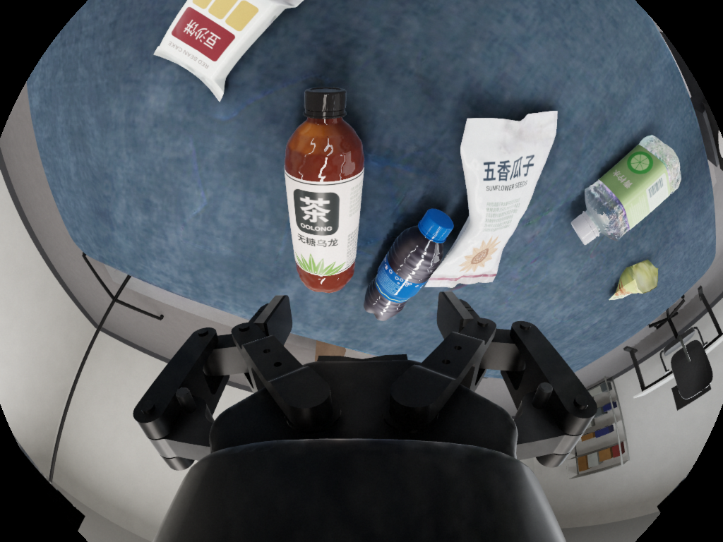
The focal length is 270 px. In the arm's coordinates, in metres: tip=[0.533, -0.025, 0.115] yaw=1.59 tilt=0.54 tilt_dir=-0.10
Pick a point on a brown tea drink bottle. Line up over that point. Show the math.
Brown tea drink bottle: pixel (325, 238)
Going straight down, the gripper lands at: (372, 181)
Offset right in the image ≈ -0.038 m
Offset up in the image ≈ -0.019 m
Image right, in the arm's axes = (cos(yaw), sin(yaw)) = (cos(1.59), sin(1.59)) = (-0.019, 1.000)
Image up, in the arm's axes = (-sin(yaw), cos(yaw)) = (-1.000, -0.019)
Move = offset right × image right + offset up × image up = -0.038 × (-0.019, 1.000) + (-0.019) × (-1.000, -0.019) = (0.020, -0.038) m
New position = tip + move = (0.533, -0.025) + (0.020, -0.038) = (0.553, -0.063) m
Length of the move = √(0.020² + (-0.038)²) = 0.043 m
Lined up before the move (within 0.02 m)? 0.043 ≥ 0.02, so no
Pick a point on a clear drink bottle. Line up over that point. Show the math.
Clear drink bottle: pixel (627, 200)
Going straight down, the gripper lands at: (372, 181)
Offset right in the image ≈ 0.266 m
Offset up in the image ≈ 0.044 m, ignoring height (the point only appears below the landing spot because of the viewpoint)
Image right, in the arm's axes = (cos(yaw), sin(yaw)) = (cos(1.59), sin(1.59)) = (-0.019, 1.000)
Image up, in the arm's axes = (-sin(yaw), cos(yaw)) = (-1.000, -0.019)
Move = offset right × image right + offset up × image up = 0.266 × (-0.019, 1.000) + 0.044 × (-1.000, -0.019) = (-0.049, 0.265) m
New position = tip + move = (0.533, -0.025) + (-0.049, 0.265) = (0.484, 0.240) m
Length of the move = √((-0.049)² + 0.265²) = 0.269 m
Lined up before the move (within 0.02 m)? 0.269 ≥ 0.02, so no
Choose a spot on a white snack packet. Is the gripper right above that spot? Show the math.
White snack packet: pixel (505, 183)
Going straight down, the gripper lands at: (372, 181)
Offset right in the image ≈ 0.115 m
Offset up in the image ≈ 0.031 m
Image right, in the arm's axes = (cos(yaw), sin(yaw)) = (cos(1.59), sin(1.59)) = (-0.019, 1.000)
Image up, in the arm's axes = (-sin(yaw), cos(yaw)) = (-1.000, -0.019)
Move = offset right × image right + offset up × image up = 0.115 × (-0.019, 1.000) + 0.031 × (-1.000, -0.019) = (-0.033, 0.114) m
New position = tip + move = (0.533, -0.025) + (-0.033, 0.114) = (0.500, 0.089) m
Length of the move = √((-0.033)² + 0.114²) = 0.119 m
Lined up (within 0.02 m)? 0.119 ≥ 0.02, so no
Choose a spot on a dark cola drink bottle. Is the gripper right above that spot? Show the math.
Dark cola drink bottle: pixel (412, 248)
Going straight down, the gripper lands at: (372, 181)
Offset right in the image ≈ 0.041 m
Offset up in the image ≈ -0.049 m
Image right, in the arm's axes = (cos(yaw), sin(yaw)) = (cos(1.59), sin(1.59)) = (-0.019, 1.000)
Image up, in the arm's axes = (-sin(yaw), cos(yaw)) = (-1.000, -0.019)
Move = offset right × image right + offset up × image up = 0.041 × (-0.019, 1.000) + (-0.049) × (-1.000, -0.019) = (0.048, 0.042) m
New position = tip + move = (0.533, -0.025) + (0.048, 0.042) = (0.581, 0.017) m
Length of the move = √(0.048² + 0.042²) = 0.064 m
Lined up (within 0.02 m)? 0.064 ≥ 0.02, so no
